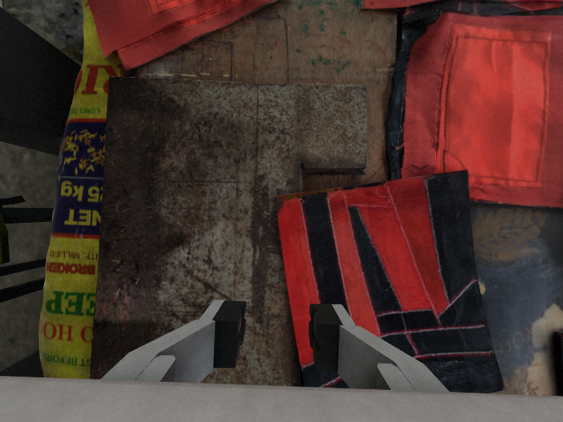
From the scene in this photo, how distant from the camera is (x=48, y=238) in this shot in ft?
3.129

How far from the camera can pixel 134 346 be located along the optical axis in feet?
0.584

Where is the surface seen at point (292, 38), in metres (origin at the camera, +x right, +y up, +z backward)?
(0.013, 0.212, -0.207)

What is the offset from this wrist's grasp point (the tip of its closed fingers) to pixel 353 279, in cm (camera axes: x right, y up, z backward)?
(8.3, -2.6, -10.7)

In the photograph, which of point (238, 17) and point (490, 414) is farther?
point (238, 17)

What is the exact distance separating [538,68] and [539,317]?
11.12 inches

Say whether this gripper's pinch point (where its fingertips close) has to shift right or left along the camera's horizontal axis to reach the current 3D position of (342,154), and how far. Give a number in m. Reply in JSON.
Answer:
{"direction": "right", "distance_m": 0.071}

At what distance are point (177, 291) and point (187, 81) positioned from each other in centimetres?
23.4

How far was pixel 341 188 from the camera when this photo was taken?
0.188m

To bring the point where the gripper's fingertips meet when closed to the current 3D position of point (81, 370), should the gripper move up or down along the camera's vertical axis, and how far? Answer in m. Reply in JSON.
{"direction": "down", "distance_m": 0.147}

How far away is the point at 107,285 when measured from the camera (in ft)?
0.592

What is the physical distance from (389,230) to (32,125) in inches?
20.13

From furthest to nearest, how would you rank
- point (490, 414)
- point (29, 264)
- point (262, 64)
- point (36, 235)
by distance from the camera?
point (36, 235) → point (29, 264) → point (262, 64) → point (490, 414)

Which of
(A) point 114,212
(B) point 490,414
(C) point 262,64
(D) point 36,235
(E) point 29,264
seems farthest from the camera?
(D) point 36,235

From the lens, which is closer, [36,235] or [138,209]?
[138,209]

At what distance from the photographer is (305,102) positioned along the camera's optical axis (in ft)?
0.630

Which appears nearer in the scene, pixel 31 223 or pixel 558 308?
pixel 558 308

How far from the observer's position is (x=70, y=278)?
0.211 m

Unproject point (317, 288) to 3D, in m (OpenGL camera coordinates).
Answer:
(0.038, -0.084, -0.182)

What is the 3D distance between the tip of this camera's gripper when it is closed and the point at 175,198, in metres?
0.168

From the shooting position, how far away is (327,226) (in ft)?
0.609

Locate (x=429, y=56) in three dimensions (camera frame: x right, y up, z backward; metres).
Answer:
(0.173, 0.181, -0.196)

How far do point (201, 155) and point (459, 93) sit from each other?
0.297m

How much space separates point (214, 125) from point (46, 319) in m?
0.322

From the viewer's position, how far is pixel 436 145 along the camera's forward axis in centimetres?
19.4

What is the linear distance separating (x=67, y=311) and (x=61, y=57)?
0.394 metres

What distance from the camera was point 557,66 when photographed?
19.1cm
